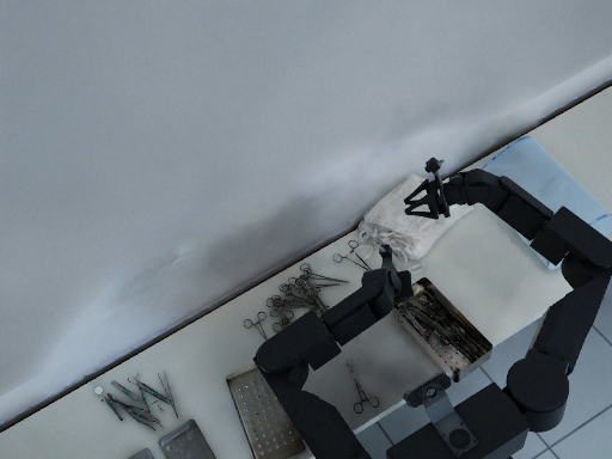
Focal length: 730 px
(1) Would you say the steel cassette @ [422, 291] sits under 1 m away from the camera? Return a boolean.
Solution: false
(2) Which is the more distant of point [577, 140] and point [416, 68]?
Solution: point [577, 140]
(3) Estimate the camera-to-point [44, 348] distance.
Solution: 1.80 m
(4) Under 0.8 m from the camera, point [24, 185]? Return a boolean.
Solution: false
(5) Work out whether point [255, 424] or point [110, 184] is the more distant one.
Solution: point [255, 424]
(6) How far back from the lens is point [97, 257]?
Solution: 1.68 m
